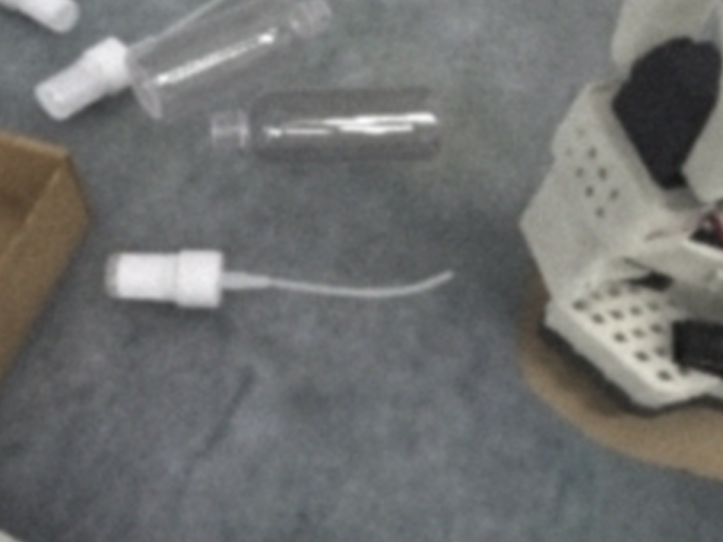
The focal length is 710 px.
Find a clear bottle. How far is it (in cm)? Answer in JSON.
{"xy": [239, 55], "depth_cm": 34.4}
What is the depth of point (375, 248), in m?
0.333
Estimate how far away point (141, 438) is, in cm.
27.2
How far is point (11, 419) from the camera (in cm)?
27.0
